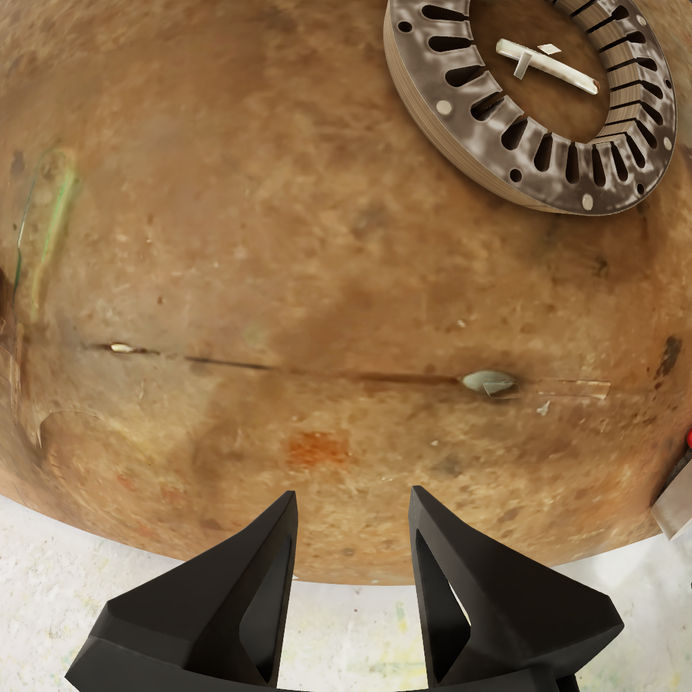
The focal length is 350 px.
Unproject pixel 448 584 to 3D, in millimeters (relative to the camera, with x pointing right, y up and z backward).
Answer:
(29, -68, -79)

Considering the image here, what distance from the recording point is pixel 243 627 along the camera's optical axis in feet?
0.235

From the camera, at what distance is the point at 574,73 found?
0.304ft

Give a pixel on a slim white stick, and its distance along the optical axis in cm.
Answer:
(509, 46), 9.1 cm

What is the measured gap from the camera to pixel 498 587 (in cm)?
4.4

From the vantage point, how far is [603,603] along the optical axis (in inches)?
1.25

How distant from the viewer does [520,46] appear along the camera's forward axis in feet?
0.298

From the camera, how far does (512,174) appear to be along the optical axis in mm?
105

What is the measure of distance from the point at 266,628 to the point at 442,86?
0.174m

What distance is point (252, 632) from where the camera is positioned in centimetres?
7.1

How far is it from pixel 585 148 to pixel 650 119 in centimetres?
4.8

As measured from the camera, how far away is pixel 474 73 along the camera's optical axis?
0.301 feet

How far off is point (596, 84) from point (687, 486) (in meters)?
0.267

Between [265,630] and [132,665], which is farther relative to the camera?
[265,630]

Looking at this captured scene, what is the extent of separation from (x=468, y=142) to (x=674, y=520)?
0.985 ft

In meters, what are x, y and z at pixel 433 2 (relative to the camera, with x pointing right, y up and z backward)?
(0.031, 0.120, -0.075)

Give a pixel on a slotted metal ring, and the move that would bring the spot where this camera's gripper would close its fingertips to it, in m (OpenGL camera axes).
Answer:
[532,161], offset (0.063, 0.118, 0.010)

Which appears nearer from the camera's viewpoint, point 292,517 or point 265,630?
point 265,630

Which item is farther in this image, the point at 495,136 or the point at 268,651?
the point at 495,136
